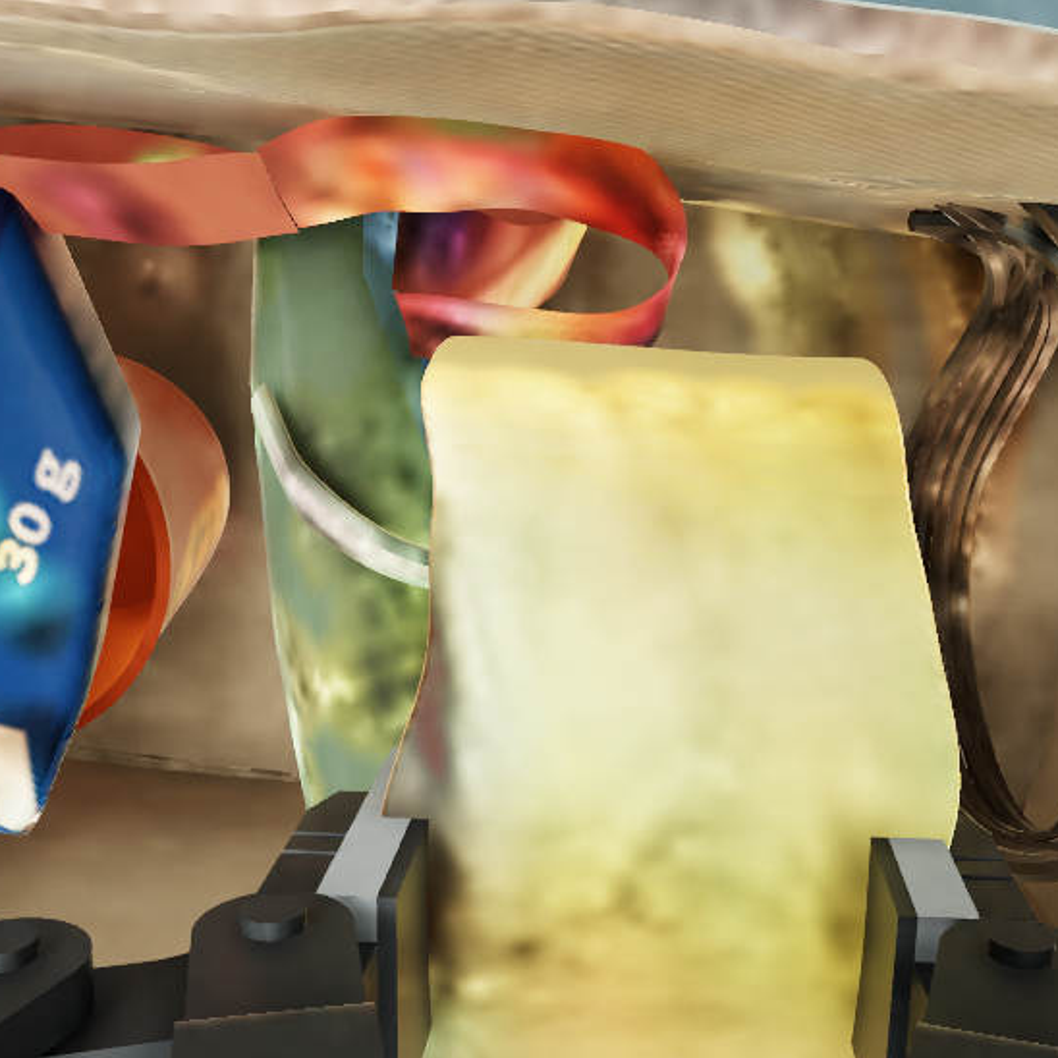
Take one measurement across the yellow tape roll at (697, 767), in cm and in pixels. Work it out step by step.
Actual size ≈ 5.0 cm
Edges: (405, 726), (959, 759)
Size in pixels = sqrt((959 - 405)^2 + (759 - 726)^2) = 555 px
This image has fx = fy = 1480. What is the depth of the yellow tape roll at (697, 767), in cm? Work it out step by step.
Depth = focal length * actual size / size in pixels = 1480 * 5.0 / 555 = 13.3 cm
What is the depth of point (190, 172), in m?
0.19
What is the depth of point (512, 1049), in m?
0.14
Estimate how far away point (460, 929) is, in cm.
13.6
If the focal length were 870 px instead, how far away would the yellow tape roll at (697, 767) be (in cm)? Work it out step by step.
Depth = focal length * actual size / size in pixels = 870 * 5.0 / 555 = 7.8 cm
